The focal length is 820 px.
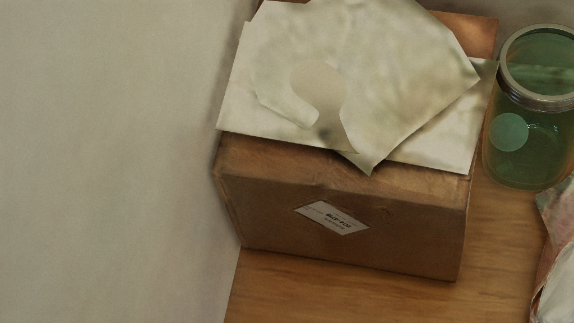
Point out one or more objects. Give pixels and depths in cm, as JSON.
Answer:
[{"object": "crumpled off-white sheet", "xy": [390, 61], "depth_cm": 71.3}, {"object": "white paper", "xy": [309, 76], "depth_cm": 70.8}]

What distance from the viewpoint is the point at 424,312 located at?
788 millimetres

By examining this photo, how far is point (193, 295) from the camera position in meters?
0.698

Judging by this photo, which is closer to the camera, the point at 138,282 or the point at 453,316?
the point at 138,282

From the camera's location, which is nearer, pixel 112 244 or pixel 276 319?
pixel 112 244

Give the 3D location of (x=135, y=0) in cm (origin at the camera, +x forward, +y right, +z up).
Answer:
(51.1, -9.4, 10.1)

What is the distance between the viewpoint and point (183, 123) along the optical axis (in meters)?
0.625

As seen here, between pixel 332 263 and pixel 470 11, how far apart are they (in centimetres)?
28.5

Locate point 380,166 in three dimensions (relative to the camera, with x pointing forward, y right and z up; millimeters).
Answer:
(684, 78, -4)

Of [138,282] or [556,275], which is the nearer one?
[138,282]

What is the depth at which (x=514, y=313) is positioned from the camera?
2.548 ft

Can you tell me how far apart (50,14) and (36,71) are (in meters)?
0.030

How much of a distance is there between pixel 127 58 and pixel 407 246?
1.128 ft

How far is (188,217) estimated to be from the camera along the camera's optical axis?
2.171 ft

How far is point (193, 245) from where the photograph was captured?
26.83 inches

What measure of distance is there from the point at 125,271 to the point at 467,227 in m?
0.407

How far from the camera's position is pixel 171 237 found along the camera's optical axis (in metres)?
0.624

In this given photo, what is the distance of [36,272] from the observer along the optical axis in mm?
419
